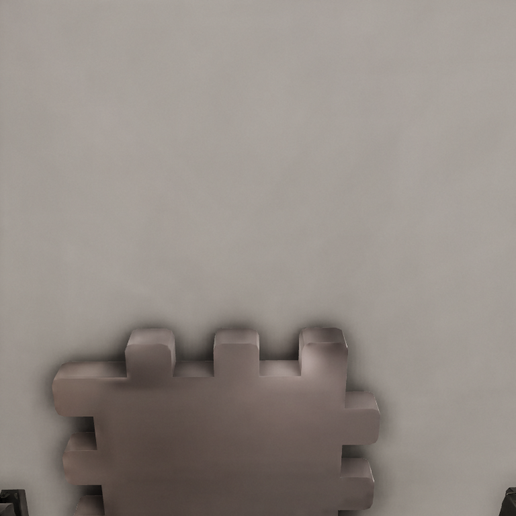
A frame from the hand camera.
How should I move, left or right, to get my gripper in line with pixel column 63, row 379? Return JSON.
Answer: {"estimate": "left"}
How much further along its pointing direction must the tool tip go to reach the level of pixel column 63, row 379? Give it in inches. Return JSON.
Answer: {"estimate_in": 0.4}
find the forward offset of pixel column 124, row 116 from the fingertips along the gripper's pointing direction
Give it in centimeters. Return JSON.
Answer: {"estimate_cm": 1.6}
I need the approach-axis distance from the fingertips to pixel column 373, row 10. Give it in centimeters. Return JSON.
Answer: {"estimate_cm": 1.7}
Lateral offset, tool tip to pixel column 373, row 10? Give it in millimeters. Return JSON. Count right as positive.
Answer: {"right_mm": 15}
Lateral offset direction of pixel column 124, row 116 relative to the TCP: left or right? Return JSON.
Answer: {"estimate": "left"}
